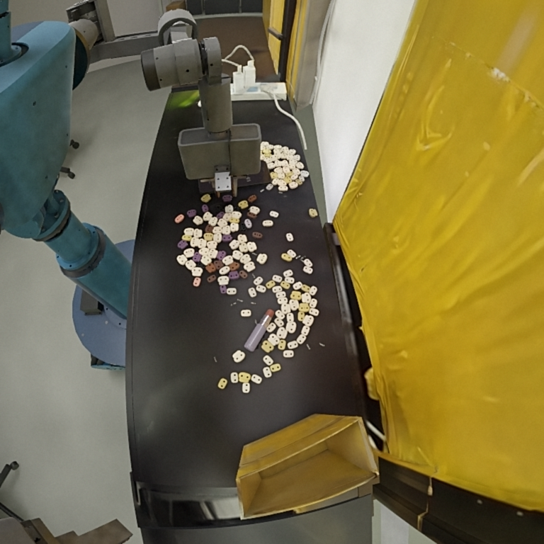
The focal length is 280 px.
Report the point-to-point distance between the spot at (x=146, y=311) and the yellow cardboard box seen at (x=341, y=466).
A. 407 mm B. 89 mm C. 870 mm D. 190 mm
A
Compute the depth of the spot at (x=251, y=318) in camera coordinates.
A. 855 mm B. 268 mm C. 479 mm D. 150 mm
C
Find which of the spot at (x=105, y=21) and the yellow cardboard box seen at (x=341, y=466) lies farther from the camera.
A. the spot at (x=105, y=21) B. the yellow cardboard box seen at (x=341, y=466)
A
